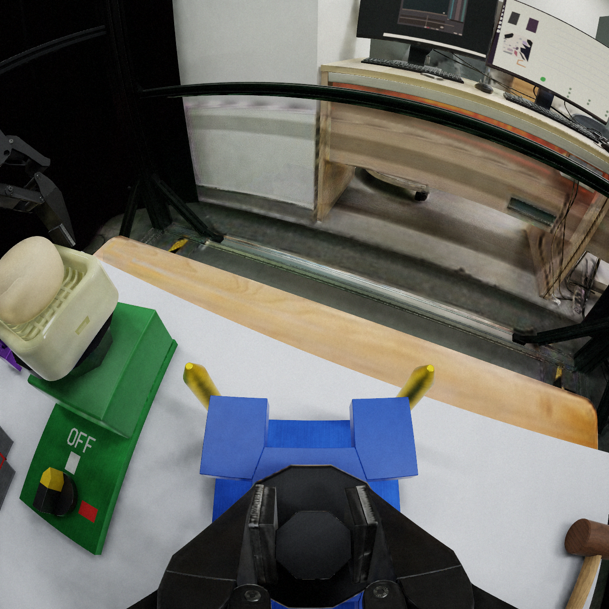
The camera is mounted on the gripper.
Between the round cream soap at pixel (36, 282) and point (527, 544), the greater distance from the camera belongs to point (527, 544).
Of point (350, 322) and point (126, 329), nearest the camera position is point (126, 329).
Along the optical axis, point (169, 404) lies beyond point (19, 157) by 0.119 m.
In this image, the depth of point (152, 368) is roughly 0.257 m.
From the lens, point (110, 431) is about 0.228 m away.
The 3D distance between the round cream soap at pixel (36, 282) and point (110, 431) comes to 0.158 m.
Taking depth into account, point (527, 544) and point (19, 157) are 0.532 m apart.
